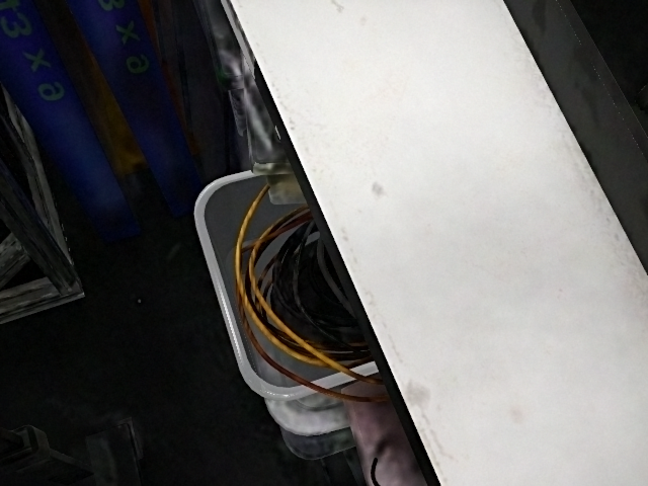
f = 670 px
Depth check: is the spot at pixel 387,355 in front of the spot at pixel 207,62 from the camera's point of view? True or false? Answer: true
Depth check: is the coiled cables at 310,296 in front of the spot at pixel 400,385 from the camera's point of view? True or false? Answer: false
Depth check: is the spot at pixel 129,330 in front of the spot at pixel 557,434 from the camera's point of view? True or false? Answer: false
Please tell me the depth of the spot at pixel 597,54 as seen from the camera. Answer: 489mm
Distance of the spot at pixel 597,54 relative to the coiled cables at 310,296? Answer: 441mm
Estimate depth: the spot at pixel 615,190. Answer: 520mm
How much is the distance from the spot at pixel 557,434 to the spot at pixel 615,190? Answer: 196mm
